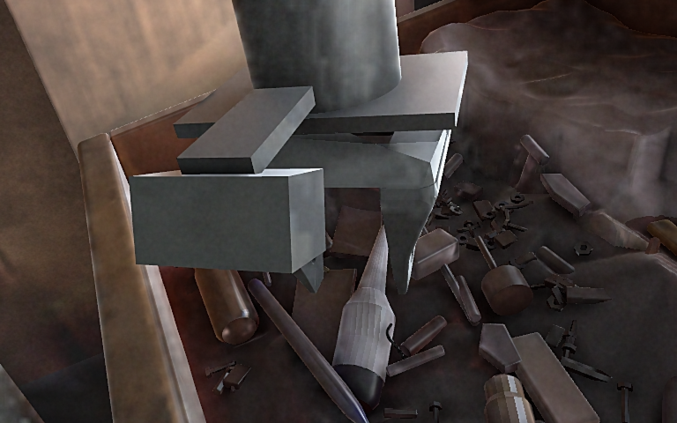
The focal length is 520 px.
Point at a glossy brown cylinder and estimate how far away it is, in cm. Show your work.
Location: (234, 308)
Edges: (206, 309), (248, 294)
Size in pixels = sqrt((248 - 206)^2 + (309 - 294)^2) = 45 px
Actual size: about 2.6 cm
Distance = focal length * actual size / size in pixels = 520 * 2.6 / 45 = 30.0 cm
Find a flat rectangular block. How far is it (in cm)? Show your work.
Location: (554, 380)
Edges: (530, 398), (566, 372)
Size in pixels = sqrt((566 - 530)^2 + (398 - 372)^2) = 44 px
Actual size: about 1.8 cm
Distance = focal length * actual size / size in pixels = 520 * 1.8 / 44 = 21.3 cm
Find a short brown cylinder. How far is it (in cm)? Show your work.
Location: (514, 293)
Edges: (481, 284), (511, 266)
Size in pixels = sqrt((511 - 481)^2 + (284 - 266)^2) = 35 px
Actual size: about 1.7 cm
Distance = focal length * actual size / size in pixels = 520 * 1.7 / 35 = 25.3 cm
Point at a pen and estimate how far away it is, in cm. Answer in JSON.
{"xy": [335, 382], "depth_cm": 23.3}
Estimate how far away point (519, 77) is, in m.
0.383
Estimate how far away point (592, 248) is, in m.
0.270
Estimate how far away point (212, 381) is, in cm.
28.2
